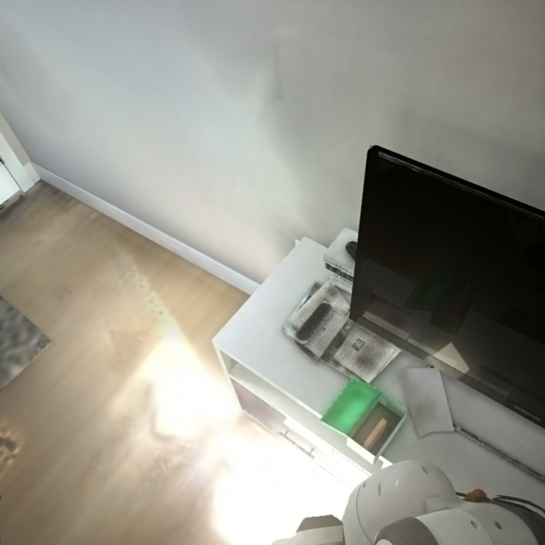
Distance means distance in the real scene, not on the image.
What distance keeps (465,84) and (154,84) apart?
951 millimetres

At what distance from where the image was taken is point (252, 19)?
1.136 meters

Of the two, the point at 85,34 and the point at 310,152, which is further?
the point at 85,34

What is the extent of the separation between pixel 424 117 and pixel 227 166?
2.405 feet

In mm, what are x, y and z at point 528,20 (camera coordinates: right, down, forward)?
(404, -397, 808)

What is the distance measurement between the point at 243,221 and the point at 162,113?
1.472 feet

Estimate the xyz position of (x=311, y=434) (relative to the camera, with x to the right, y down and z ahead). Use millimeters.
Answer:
(111, 467, 1475)

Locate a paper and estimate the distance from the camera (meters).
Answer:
(428, 391), 1.264 meters

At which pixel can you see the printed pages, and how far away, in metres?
[368, 352], 1.338 metres

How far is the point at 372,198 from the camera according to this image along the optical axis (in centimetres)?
100.2

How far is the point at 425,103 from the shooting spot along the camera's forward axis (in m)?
1.029

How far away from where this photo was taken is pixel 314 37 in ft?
3.524

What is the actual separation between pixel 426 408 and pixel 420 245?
0.459 metres

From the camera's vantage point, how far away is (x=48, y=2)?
61.48 inches

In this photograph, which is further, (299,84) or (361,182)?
(361,182)

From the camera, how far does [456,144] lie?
1.054 metres

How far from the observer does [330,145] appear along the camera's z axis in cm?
127.9

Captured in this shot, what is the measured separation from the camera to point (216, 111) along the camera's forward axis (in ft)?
4.765

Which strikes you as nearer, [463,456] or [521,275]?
[521,275]
